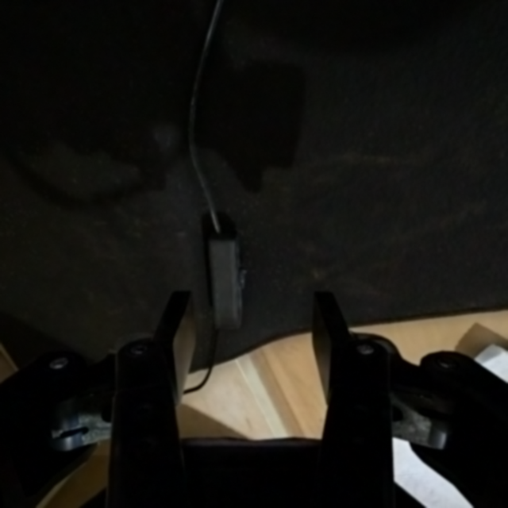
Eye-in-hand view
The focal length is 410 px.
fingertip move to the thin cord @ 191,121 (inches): 1.3 left, 2.6 up and 3.6 forward
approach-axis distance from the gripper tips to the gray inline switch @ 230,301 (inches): 2.9
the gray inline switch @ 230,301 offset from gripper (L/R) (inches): 0.5 left
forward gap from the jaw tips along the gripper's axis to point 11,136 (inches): 4.5
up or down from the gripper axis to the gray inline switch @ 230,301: down
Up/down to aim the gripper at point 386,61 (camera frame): up
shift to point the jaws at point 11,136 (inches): 5.7 left and 2.3 up
